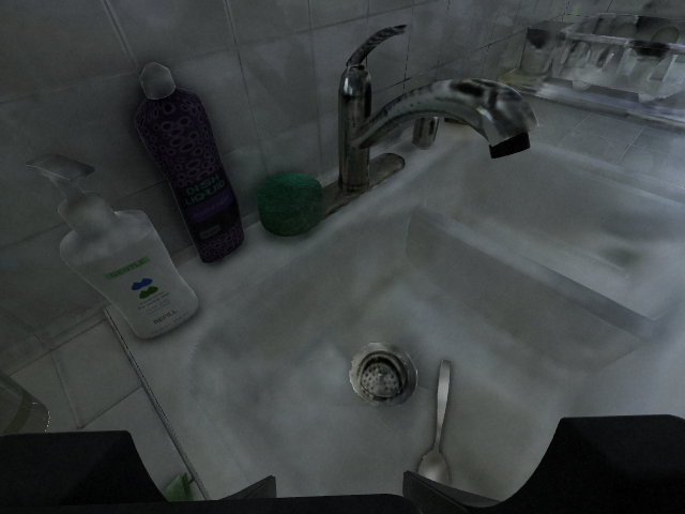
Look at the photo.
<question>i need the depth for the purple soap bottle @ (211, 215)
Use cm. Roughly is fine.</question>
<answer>39 cm</answer>
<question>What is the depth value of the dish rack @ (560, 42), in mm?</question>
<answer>766 mm</answer>
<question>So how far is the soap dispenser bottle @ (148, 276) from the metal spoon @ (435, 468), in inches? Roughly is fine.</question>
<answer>17 in</answer>
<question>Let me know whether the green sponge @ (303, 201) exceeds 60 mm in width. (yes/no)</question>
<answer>yes</answer>
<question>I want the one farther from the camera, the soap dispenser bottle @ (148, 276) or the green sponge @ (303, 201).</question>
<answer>the green sponge</answer>
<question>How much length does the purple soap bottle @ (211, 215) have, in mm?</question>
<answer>229 mm</answer>
